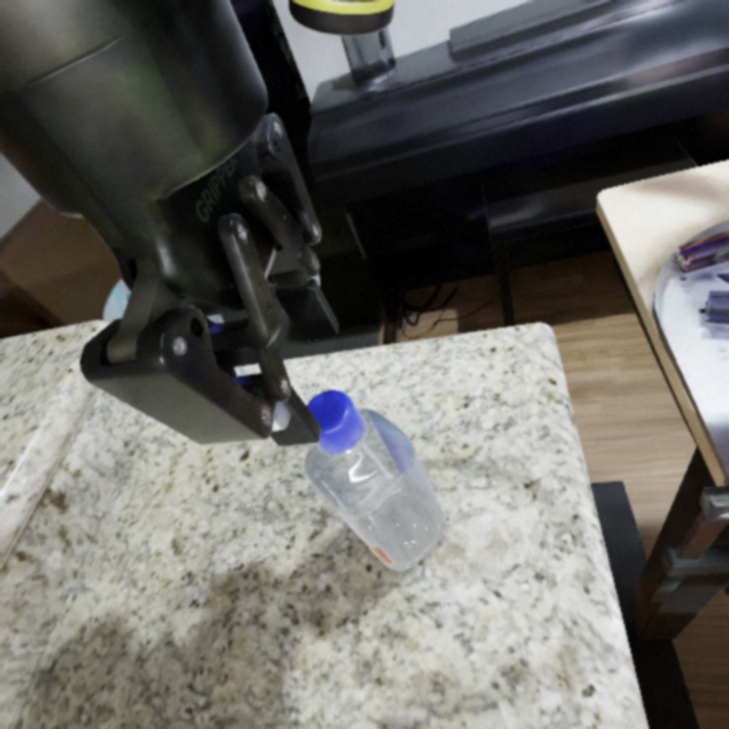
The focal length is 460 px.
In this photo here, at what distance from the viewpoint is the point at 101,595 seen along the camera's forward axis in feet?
1.416

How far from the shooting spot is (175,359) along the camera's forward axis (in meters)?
0.118

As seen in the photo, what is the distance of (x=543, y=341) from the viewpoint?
0.459m

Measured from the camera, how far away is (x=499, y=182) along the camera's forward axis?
55.14 inches

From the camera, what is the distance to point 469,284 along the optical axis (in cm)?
188.0

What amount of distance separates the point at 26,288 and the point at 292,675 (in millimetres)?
1882

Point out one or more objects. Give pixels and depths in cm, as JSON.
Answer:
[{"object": "bottle", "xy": [389, 510], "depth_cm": 28.4}]

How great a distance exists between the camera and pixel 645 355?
1436 mm

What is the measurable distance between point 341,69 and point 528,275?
3.270 ft

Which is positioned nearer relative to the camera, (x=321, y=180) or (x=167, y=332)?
(x=167, y=332)

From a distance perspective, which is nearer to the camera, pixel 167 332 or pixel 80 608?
pixel 167 332

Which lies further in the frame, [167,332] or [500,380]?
[500,380]

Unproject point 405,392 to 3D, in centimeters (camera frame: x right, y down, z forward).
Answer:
(4.2, 2.9, 47.2)

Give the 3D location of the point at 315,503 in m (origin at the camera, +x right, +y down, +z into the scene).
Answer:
(-0.045, 0.128, 0.423)

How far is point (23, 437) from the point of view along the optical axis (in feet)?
1.400

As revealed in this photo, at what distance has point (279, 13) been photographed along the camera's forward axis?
1376mm

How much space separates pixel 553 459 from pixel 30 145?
1.258 ft

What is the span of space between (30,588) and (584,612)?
460mm
